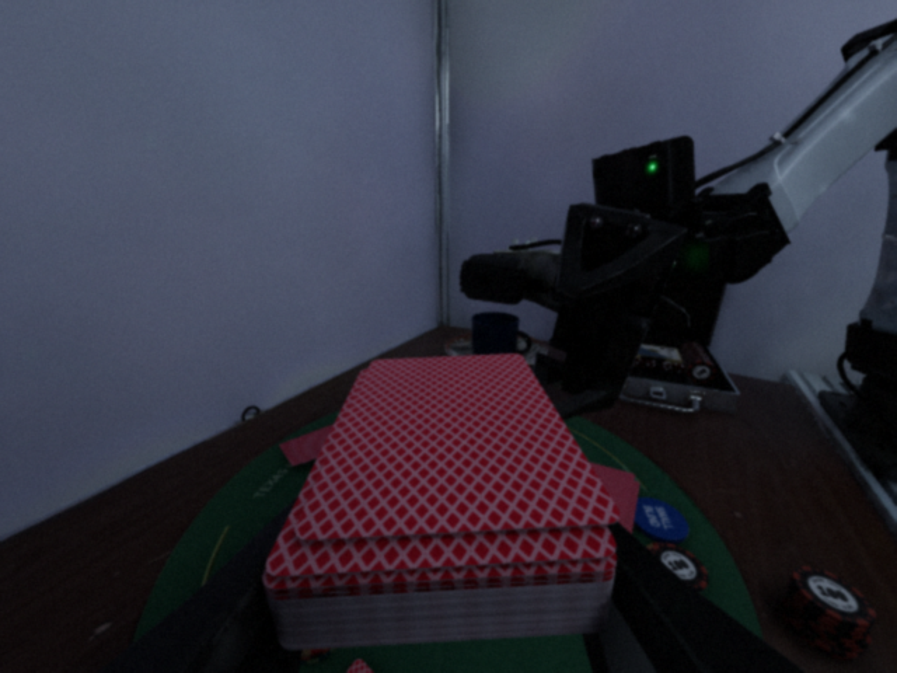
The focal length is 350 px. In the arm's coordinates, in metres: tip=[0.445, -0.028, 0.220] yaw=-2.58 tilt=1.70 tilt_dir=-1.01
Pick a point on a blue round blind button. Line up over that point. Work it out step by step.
Blue round blind button: pixel (660, 513)
Going straight down, the gripper lands: below the picture
Error right in the picture ≈ 0.205 m
Error up in the picture ≈ 0.177 m
Picture right, in the arm's axes = (cos(yaw), sin(yaw)) = (cos(-2.58), sin(-2.58)) = (-0.846, -0.533)
Picture up, in the arm's axes = (-sin(yaw), cos(yaw)) = (0.533, -0.846)
Move = error right * picture right + error up * picture up = 0.205 * (-0.846, -0.533) + 0.177 * (0.533, -0.846) = (-0.079, -0.259) m
New position = tip + move = (0.445, -0.028) + (-0.079, -0.259) = (0.366, -0.287) m
Distance to move = sqrt((-0.079)^2 + (-0.259)^2) = 0.271 m
Lined up before moving (within 0.02 m)? 0.271 >= 0.02, so no
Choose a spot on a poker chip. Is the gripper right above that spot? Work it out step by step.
Poker chip: pixel (841, 609)
Going straight down, the gripper lands: below the picture
Error right in the picture ≈ 0.261 m
Error up in the picture ≈ 0.077 m
Picture right, in the arm's axes = (cos(yaw), sin(yaw)) = (cos(-2.58), sin(-2.58)) = (-0.846, -0.533)
Picture up, in the arm's axes = (-sin(yaw), cos(yaw)) = (0.533, -0.846)
Move = error right * picture right + error up * picture up = 0.261 * (-0.846, -0.533) + 0.077 * (0.533, -0.846) = (-0.180, -0.204) m
New position = tip + move = (0.445, -0.028) + (-0.180, -0.204) = (0.265, -0.232) m
Distance to move = sqrt((-0.180)^2 + (-0.204)^2) = 0.272 m
Lined up (within 0.02 m)? 0.272 >= 0.02, so no
